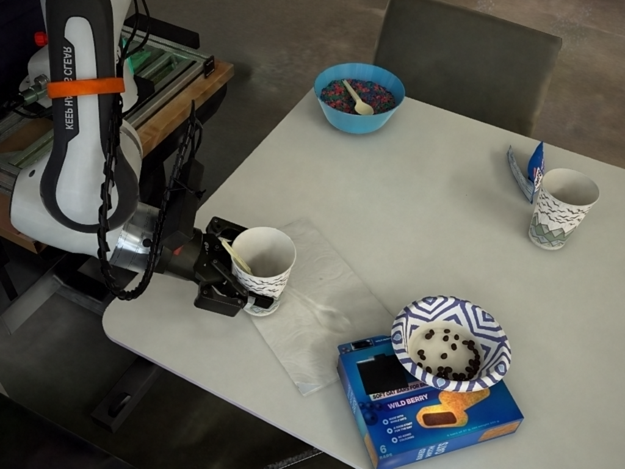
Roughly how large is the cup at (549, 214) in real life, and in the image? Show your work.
True size ≈ 13.3 cm
Edges: (531, 239), (582, 172)
Size in the image = sqrt((582 - 531)^2 + (239 - 172)^2) = 84 px
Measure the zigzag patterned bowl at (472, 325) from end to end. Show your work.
True size ≈ 15.1 cm
Edges: (396, 316), (506, 371)
Size in the image = sqrt((506 - 396)^2 + (371 - 316)^2) = 123 px
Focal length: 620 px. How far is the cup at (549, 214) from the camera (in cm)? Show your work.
Depth = focal length * true size / size in the image = 620 * 13.3 / 84 = 98.2 cm
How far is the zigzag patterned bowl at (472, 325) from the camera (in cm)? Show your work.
Depth = focal length * true size / size in the image = 620 * 15.1 / 123 = 76.1 cm
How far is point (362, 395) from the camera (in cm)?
78.2
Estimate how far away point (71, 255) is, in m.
1.769
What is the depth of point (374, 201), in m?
1.083
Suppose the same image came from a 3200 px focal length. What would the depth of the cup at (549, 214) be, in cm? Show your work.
Depth = focal length * true size / size in the image = 3200 * 13.3 / 84 = 506.7 cm
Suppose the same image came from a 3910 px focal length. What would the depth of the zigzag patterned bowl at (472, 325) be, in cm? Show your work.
Depth = focal length * true size / size in the image = 3910 * 15.1 / 123 = 480.0 cm
